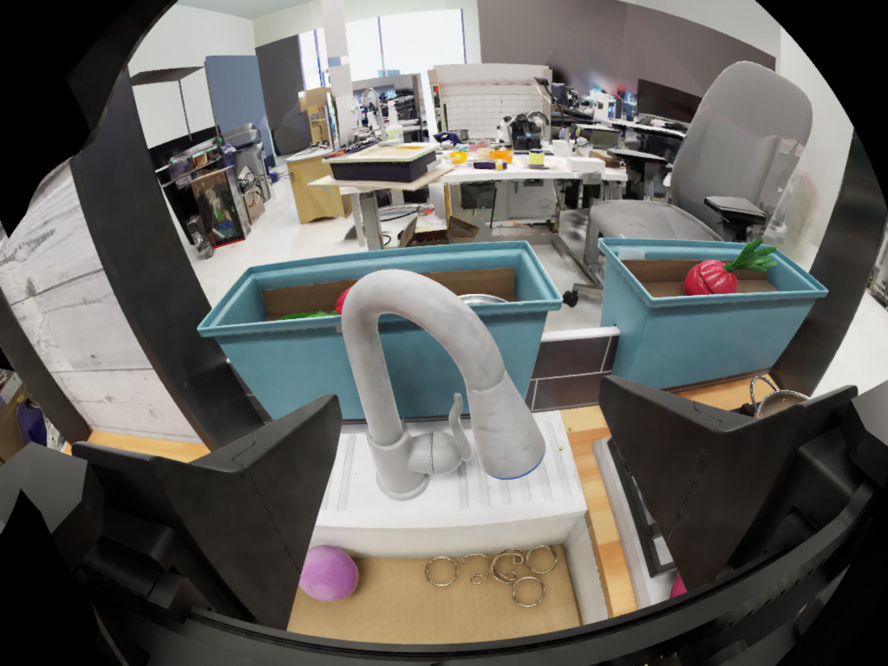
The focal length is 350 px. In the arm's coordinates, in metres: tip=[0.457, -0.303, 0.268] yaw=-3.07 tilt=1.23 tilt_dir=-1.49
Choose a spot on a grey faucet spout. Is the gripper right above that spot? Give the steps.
Grey faucet spout: pixel (460, 331)
Where the gripper would land: (473, 587)
Gap right in the image ~ -0.001 m
Gap up in the image ~ 0.037 m
Image right, in the arm's axes = (cos(yaw), sin(yaw)) = (cos(-3.07), sin(-3.07)) = (-0.997, -0.072)
Image up, in the arm's axes = (-sin(yaw), cos(yaw)) = (0.072, -0.997)
Move = gap right * image right + gap up * image up = -0.001 * (-0.997, -0.072) + 0.037 * (0.072, -0.997) = (0.004, -0.037) m
New position = tip + move = (0.457, -0.303) + (0.004, -0.037) = (0.461, -0.340) m
Distance to move = sqrt(0.004**2 + (-0.037)**2) = 0.037 m
Lined up (within 0.02 m)? 0.037 >= 0.02, so no
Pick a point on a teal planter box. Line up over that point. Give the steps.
Teal planter box: pixel (705, 323)
Where the gripper would land: (473, 587)
Gap right in the image ~ 0.211 m
Gap up in the image ~ 0.113 m
Image right, in the arm's axes = (cos(yaw), sin(yaw)) = (cos(-3.07), sin(-3.07)) = (-0.997, -0.072)
Image up, in the arm's axes = (-sin(yaw), cos(yaw)) = (0.072, -0.997)
Move = gap right * image right + gap up * image up = 0.211 * (-0.997, -0.072) + 0.113 * (0.072, -0.997) = (-0.202, -0.128) m
New position = tip + move = (0.457, -0.303) + (-0.202, -0.128) = (0.255, -0.431) m
Distance to move = sqrt((-0.202)**2 + (-0.128)**2) = 0.239 m
Lined up before moving (within 0.02 m)? 0.239 >= 0.02, so no
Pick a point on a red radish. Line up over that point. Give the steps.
Red radish: pixel (700, 283)
Where the gripper would land: (473, 587)
Gap right in the image ~ 0.220 m
Gap up in the image ~ 0.145 m
Image right, in the arm's axes = (cos(yaw), sin(yaw)) = (cos(-3.07), sin(-3.07)) = (-0.997, -0.072)
Image up, in the arm's axes = (-sin(yaw), cos(yaw)) = (0.072, -0.997)
Move = gap right * image right + gap up * image up = 0.220 * (-0.997, -0.072) + 0.145 * (0.072, -0.997) = (-0.209, -0.160) m
New position = tip + move = (0.457, -0.303) + (-0.209, -0.160) = (0.248, -0.463) m
Distance to move = sqrt((-0.209)**2 + (-0.160)**2) = 0.263 m
Lined up before moving (within 0.02 m)? 0.263 >= 0.02, so no
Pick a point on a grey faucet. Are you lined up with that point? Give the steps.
Grey faucet: pixel (411, 453)
Where the gripper would land: (473, 587)
Gap right in the image ~ -0.041 m
Gap up in the image ~ 0.079 m
Image right, in the arm's axes = (cos(yaw), sin(yaw)) = (cos(-3.07), sin(-3.07)) = (-0.997, -0.072)
Image up, in the arm's axes = (-sin(yaw), cos(yaw)) = (0.072, -0.997)
Move = gap right * image right + gap up * image up = -0.041 * (-0.997, -0.072) + 0.079 * (0.072, -0.997) = (0.047, -0.076) m
New position = tip + move = (0.457, -0.303) + (0.047, -0.076) = (0.504, -0.379) m
Distance to move = sqrt(0.047**2 + (-0.076)**2) = 0.089 m
Lined up (within 0.02 m)? 0.089 >= 0.02, so no
